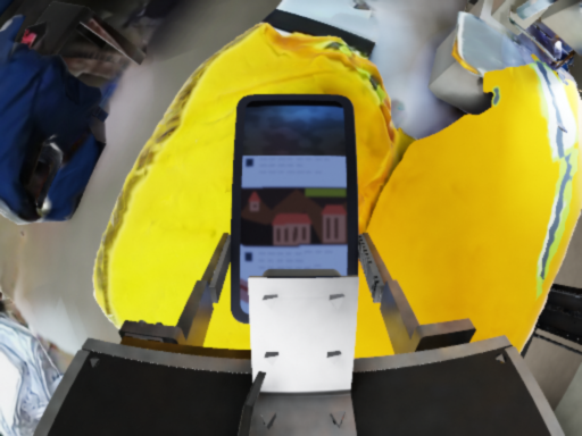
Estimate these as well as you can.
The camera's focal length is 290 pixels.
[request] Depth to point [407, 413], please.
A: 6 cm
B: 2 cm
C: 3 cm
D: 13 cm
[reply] A
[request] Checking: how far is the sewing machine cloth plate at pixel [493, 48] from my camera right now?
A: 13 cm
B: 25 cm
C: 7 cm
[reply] B
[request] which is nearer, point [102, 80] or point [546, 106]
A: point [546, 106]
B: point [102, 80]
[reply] A
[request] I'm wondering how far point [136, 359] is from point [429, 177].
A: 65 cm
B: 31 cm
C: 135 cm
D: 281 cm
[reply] B
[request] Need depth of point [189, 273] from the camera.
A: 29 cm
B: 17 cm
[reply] A
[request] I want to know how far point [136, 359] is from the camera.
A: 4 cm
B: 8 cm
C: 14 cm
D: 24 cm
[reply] B
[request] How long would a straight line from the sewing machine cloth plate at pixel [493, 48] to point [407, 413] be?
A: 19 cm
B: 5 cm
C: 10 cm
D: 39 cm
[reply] D
